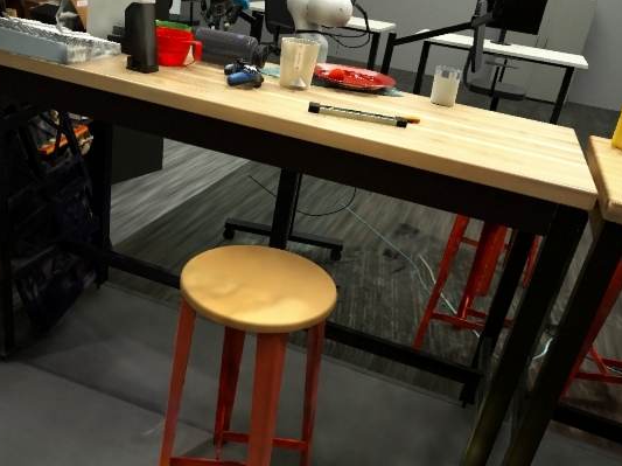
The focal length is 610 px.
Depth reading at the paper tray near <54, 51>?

1.45 m

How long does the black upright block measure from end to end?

0.16 m

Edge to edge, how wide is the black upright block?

0.08 m

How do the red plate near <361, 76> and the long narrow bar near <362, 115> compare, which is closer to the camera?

the long narrow bar

